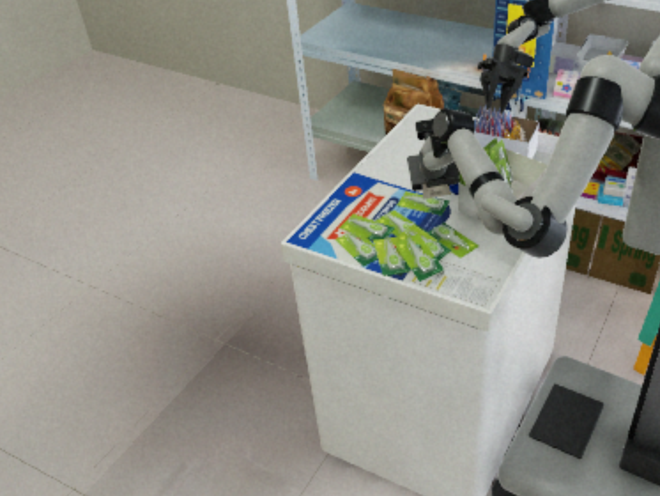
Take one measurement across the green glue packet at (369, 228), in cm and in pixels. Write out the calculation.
True size ≈ 10.8 cm
Edges: (345, 221), (388, 235)
Size in pixels = √((388 − 345)² + (235 − 221)²) = 45 px
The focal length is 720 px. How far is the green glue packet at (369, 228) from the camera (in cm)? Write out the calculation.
Depth = focal length × true size / size in pixels = 720 × 10.8 / 45 = 172.8 cm
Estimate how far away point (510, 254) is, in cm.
157.7
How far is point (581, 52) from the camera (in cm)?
262.6
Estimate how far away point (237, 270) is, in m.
2.775
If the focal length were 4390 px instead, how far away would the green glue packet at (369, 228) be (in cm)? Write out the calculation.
Depth = focal length × true size / size in pixels = 4390 × 10.8 / 45 = 1053.6 cm
